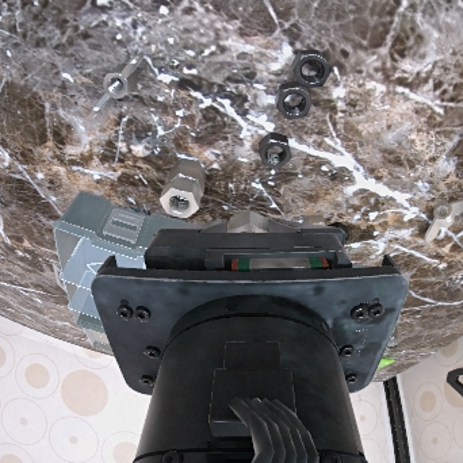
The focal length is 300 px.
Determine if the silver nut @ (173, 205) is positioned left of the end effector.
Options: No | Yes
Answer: Yes
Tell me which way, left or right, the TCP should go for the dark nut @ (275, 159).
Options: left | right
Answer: right
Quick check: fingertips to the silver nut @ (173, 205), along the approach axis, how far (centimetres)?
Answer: 1.9 cm
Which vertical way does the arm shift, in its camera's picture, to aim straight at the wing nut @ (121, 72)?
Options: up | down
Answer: up
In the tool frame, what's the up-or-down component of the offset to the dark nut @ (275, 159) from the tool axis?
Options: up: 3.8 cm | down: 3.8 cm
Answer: up: 3.8 cm
